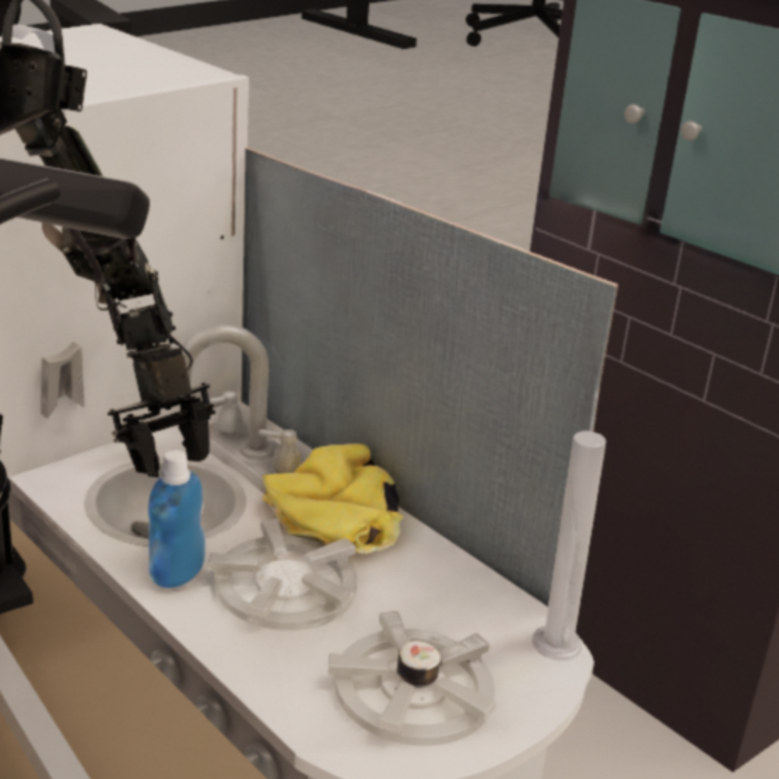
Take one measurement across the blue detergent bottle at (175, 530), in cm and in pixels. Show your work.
True size ≈ 5.1 cm
Edges: (148, 530), (202, 530)
Size in pixels = 202 - 148 = 54 px
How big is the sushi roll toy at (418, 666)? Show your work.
True size ≈ 3.7 cm
Edges: (418, 642), (418, 687)
Size in pixels = 687 - 642 = 45 px
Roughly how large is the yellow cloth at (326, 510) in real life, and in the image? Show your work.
True size ≈ 12.0 cm
Edges: (286, 531), (391, 477)
Size in pixels = √((391 - 286)² + (531 - 477)²) = 118 px
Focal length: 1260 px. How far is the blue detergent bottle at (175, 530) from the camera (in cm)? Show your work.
Distance from the camera = focal length · true size / size in pixels = 1260 · 5.1 / 54 = 119.0 cm
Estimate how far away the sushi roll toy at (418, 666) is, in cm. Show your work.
Distance from the camera = focal length · true size / size in pixels = 1260 · 3.7 / 45 = 103.6 cm
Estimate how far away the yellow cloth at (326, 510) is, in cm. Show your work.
Distance from the camera = focal length · true size / size in pixels = 1260 · 12.0 / 118 = 128.1 cm
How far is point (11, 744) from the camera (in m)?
0.83
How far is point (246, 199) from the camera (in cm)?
133.3
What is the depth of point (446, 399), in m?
1.16
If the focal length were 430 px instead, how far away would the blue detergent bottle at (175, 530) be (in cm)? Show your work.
Distance from the camera = focal length · true size / size in pixels = 430 · 5.1 / 54 = 40.6 cm
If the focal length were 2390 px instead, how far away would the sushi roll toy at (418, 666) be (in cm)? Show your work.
Distance from the camera = focal length · true size / size in pixels = 2390 · 3.7 / 45 = 196.5 cm
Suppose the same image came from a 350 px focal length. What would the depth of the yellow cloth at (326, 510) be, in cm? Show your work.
Distance from the camera = focal length · true size / size in pixels = 350 · 12.0 / 118 = 35.6 cm
